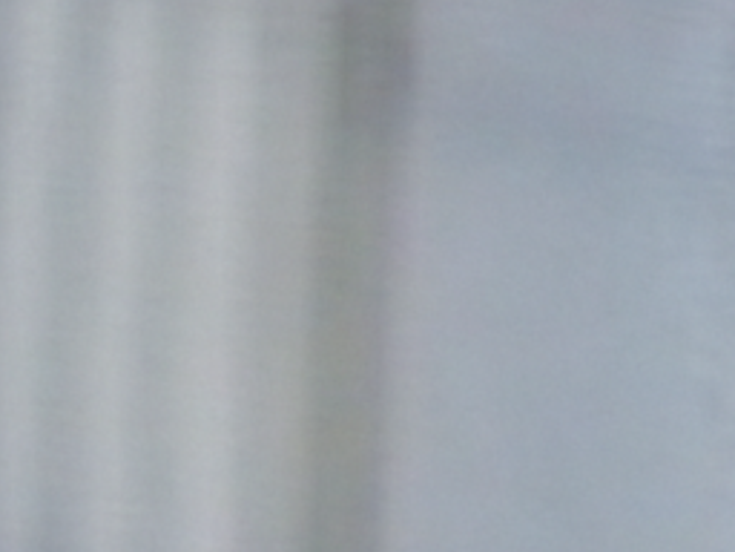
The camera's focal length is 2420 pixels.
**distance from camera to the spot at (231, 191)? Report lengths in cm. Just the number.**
14.2

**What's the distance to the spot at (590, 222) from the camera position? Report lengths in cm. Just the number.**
15.0

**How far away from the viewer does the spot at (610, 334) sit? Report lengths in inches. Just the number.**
5.9

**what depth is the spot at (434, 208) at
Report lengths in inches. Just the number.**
5.8

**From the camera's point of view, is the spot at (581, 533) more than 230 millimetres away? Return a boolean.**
false

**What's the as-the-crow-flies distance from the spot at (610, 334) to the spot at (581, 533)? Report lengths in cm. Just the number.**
1.2

